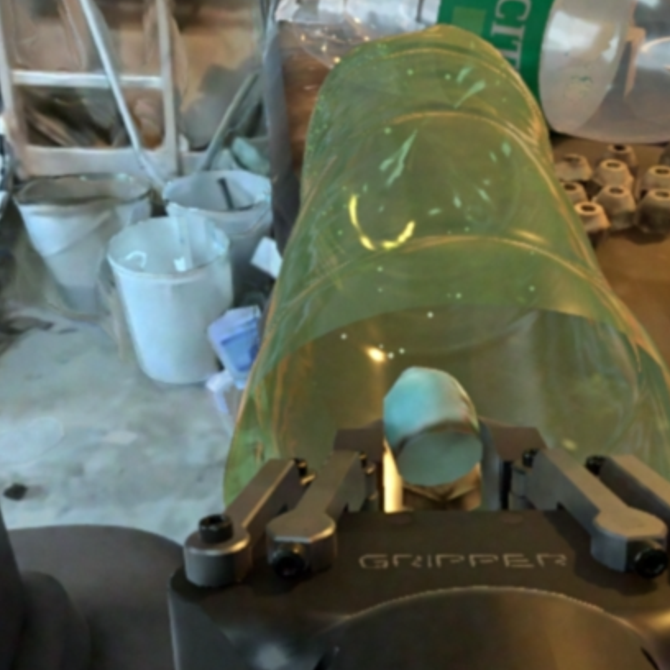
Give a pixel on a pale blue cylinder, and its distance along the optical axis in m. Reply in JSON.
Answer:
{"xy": [422, 447], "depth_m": 0.205}

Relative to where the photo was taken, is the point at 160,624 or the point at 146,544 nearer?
the point at 160,624

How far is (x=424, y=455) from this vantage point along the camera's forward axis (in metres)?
0.21

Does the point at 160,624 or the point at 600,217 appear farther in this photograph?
the point at 160,624

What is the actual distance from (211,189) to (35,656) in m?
1.24

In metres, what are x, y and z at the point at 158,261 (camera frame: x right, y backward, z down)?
(-0.362, -1.618, -0.148)

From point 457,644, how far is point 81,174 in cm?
189.2

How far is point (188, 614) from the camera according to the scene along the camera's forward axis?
0.11 meters

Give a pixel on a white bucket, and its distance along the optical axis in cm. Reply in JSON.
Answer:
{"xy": [225, 207], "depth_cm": 178.5}

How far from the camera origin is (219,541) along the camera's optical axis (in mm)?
115

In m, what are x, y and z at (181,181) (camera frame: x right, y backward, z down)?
(-0.330, -1.710, -0.329)

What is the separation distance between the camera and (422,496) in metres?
0.23

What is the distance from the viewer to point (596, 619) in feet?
0.28

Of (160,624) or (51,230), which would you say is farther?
(51,230)

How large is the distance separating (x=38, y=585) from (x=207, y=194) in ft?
3.80

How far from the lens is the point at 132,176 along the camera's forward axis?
1.82 metres

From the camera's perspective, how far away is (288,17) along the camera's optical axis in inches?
29.34

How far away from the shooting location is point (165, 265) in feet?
5.34
